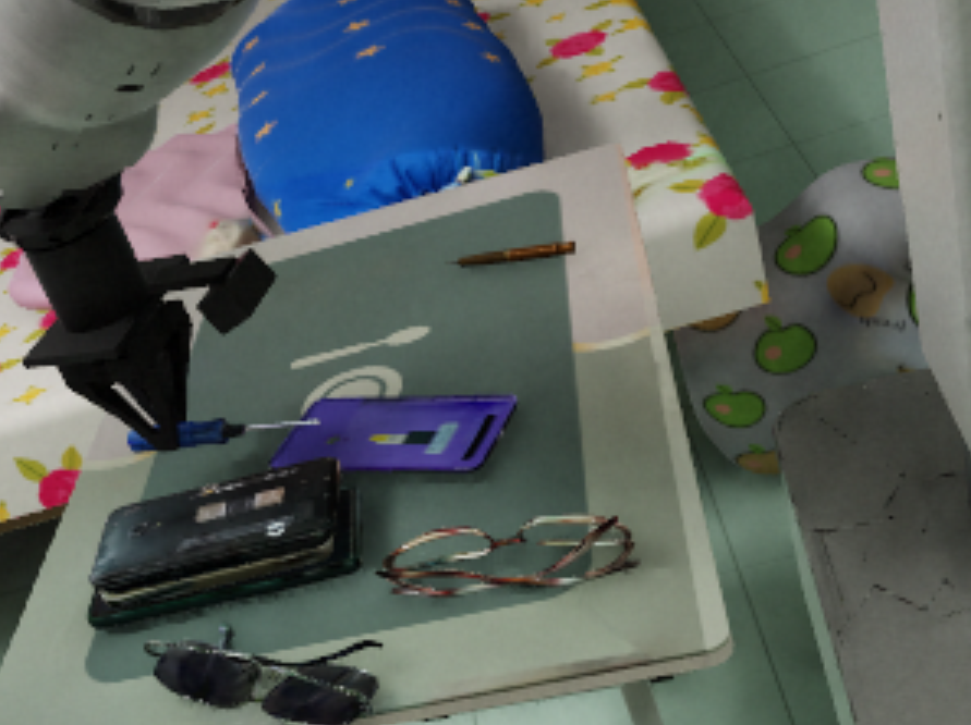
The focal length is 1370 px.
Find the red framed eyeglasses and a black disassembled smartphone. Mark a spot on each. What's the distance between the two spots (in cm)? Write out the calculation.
Red framed eyeglasses: pixel (446, 550), depth ≈ 72.3 cm
Black disassembled smartphone: pixel (312, 511), depth ≈ 75.3 cm
Offset across the image ≈ 7.3 cm
Depth offset = 75.3 − 72.3 = 3.0 cm
Total distance = √(offset across the image² + depth offset²) = √(7.3² + 3.0²) = 7.9 cm
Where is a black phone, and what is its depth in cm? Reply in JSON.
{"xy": [348, 560], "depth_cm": 75.2}
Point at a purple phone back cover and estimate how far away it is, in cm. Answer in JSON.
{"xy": [364, 442], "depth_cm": 85.3}
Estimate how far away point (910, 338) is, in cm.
138.2
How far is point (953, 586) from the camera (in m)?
1.01
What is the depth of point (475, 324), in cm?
92.5
